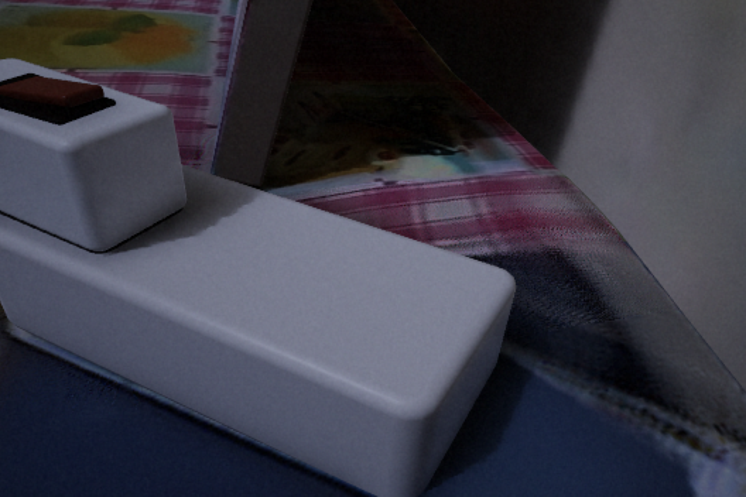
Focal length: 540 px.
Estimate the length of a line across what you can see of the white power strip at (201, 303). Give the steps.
True size ≈ 5.2 cm
Edges: (159, 393), (256, 189)
Size in the image = √((256 - 159)² + (393 - 189)²) = 226 px
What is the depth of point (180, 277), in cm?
10.8
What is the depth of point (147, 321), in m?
0.10
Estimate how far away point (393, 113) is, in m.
0.27
